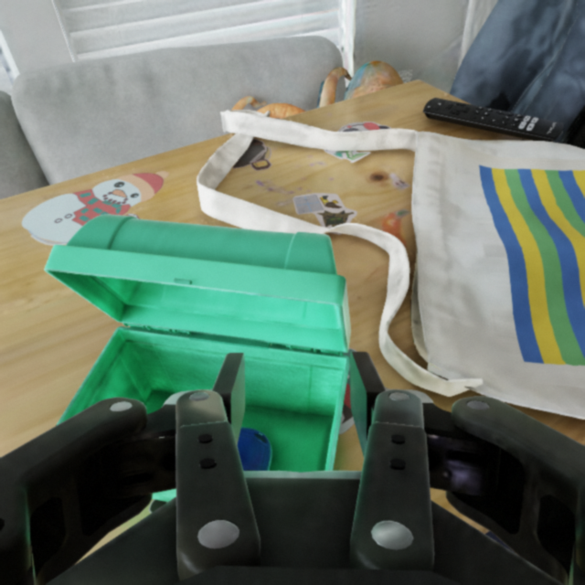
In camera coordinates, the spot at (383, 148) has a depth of 22 inches.
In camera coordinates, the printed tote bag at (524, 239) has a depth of 16 inches.
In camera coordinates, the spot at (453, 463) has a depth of 5 inches.
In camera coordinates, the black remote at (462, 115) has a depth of 23 inches.
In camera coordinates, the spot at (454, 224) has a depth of 17 inches.
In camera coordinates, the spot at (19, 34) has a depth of 50 inches.
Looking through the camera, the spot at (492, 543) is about 3 inches away.
